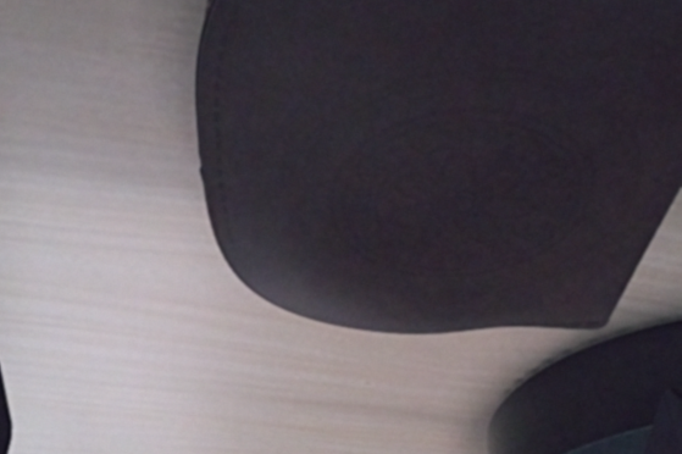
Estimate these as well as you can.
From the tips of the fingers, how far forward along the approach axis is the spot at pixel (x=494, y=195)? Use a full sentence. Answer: The remaining forward travel before the fingers are even with the spot at pixel (x=494, y=195) is 0.044 metres.
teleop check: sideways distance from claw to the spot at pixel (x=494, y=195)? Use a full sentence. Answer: The TCP must translate sideways to align with the spot at pixel (x=494, y=195), by 0.029 metres right.
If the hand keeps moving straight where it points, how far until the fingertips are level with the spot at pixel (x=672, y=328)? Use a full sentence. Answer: The axial distance from the jaws to the spot at pixel (x=672, y=328) is 0.096 metres.
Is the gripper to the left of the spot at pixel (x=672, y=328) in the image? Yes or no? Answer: Yes
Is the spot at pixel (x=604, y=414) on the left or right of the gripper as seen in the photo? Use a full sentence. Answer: Relative to the end effector, the spot at pixel (x=604, y=414) falls on the right.
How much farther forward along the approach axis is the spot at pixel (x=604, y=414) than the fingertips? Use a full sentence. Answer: The remaining forward travel before the fingers are even with the spot at pixel (x=604, y=414) is 0.083 metres.
